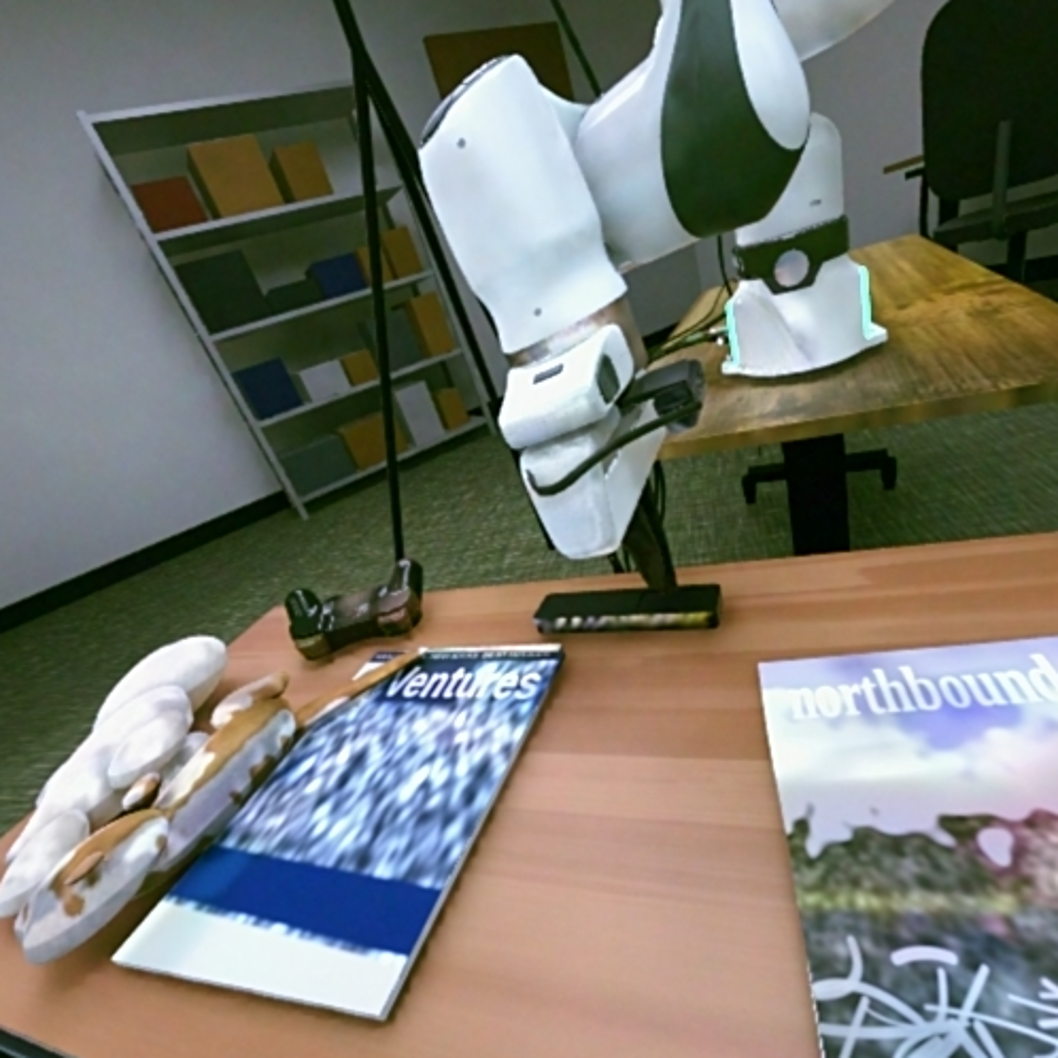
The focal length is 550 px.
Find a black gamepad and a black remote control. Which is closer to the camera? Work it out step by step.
Black gamepad: at (326, 625), depth ~ 57.2 cm
Black remote control: at (561, 619), depth ~ 49.1 cm
Depths: 49.1 < 57.2
Closer: black remote control
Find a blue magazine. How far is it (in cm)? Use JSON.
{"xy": [332, 844], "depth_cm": 35.2}
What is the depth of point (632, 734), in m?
0.375
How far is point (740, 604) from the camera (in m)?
0.464
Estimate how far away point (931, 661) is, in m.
0.348
